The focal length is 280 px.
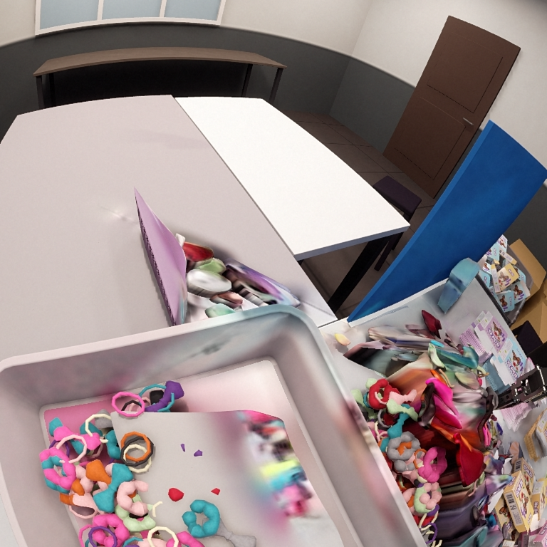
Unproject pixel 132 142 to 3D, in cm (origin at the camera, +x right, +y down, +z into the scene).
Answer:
(-40.7, -38.0, 69.2)

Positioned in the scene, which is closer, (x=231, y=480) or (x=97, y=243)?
(x=231, y=480)

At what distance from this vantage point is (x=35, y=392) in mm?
237

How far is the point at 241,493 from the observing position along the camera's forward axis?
0.224m

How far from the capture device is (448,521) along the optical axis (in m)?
0.216

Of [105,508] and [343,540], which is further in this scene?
[343,540]

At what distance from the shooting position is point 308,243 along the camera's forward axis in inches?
22.97

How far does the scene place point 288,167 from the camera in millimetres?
778

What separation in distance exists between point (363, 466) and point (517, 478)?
0.355 meters

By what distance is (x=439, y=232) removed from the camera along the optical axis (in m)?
0.343

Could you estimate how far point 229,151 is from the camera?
2.494 ft

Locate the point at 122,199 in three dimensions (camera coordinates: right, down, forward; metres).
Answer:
(-0.322, -0.159, 0.534)

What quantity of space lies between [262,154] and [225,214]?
320mm

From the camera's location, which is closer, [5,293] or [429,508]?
[429,508]

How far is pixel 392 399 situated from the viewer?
33.1 centimetres

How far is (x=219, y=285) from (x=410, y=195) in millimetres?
1536

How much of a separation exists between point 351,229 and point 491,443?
0.536 m
